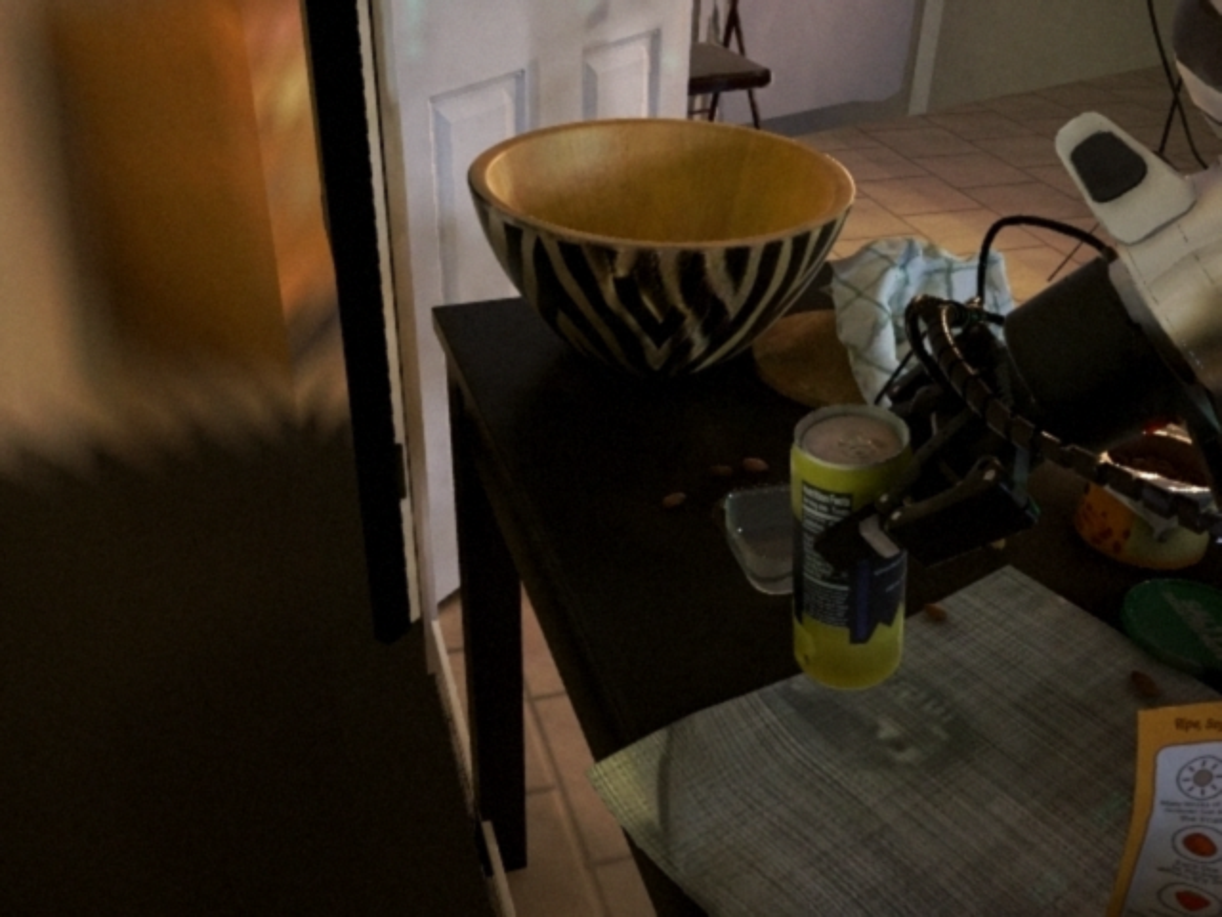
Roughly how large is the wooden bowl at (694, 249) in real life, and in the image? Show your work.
True span ≈ 26.0 cm
Edges: (491, 248), (832, 248)
Span in pixels = 832 - 491 = 341 px
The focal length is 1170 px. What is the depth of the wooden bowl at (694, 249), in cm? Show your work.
Depth = focal length · true span / span in pixels = 1170 · 26.0 / 341 = 89.2 cm
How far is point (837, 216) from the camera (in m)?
0.88
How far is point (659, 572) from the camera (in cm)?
75.9
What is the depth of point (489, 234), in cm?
91.0
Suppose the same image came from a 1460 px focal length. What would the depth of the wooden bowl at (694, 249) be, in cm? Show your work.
Depth = focal length · true span / span in pixels = 1460 · 26.0 / 341 = 111.3 cm
